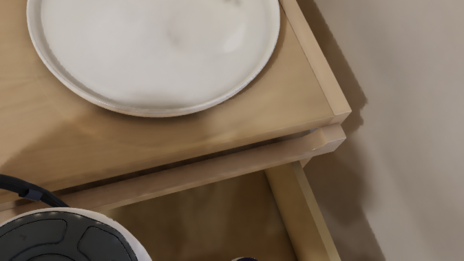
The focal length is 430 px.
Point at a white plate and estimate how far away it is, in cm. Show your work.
Pixel: (191, 26)
Opposite edges: (27, 23), (280, 23)
Size in pixels = 280 - 27 = 253 px
True size ≈ 26.2 cm
Depth = focal length · true size / size in pixels = 430 · 26.2 / 253 = 44.5 cm
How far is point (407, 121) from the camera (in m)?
0.520
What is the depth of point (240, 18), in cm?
47.3
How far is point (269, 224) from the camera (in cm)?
56.0
